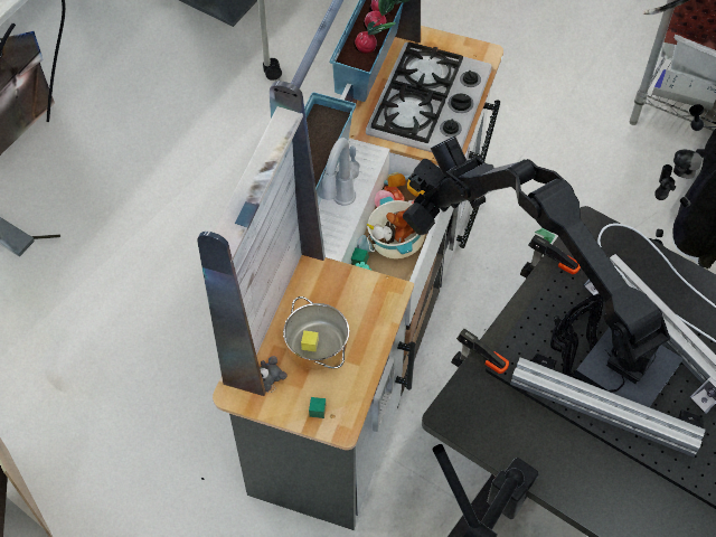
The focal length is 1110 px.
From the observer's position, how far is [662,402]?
1.99 metres

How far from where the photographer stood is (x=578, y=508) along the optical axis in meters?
1.89

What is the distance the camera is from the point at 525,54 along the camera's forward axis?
11.284 ft

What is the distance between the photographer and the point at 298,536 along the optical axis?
2600 mm

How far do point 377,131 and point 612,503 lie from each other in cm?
101.7

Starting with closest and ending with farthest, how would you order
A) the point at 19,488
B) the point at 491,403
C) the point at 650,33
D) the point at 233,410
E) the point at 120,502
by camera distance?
the point at 491,403 < the point at 233,410 < the point at 19,488 < the point at 120,502 < the point at 650,33

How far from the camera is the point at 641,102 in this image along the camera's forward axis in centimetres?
318.7

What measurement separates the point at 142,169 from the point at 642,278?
1601 millimetres

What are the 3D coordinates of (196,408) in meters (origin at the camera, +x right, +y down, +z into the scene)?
(-0.406, 0.352, 2.781)

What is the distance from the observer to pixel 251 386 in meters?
2.14

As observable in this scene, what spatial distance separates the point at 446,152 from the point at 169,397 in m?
1.03

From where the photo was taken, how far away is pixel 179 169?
319.7 cm

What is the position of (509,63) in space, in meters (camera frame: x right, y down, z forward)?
(0.468, -0.633, 3.419)

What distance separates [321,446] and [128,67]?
164.5cm

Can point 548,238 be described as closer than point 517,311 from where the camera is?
No

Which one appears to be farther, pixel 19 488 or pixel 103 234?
pixel 103 234

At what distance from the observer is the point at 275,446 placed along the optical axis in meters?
2.34
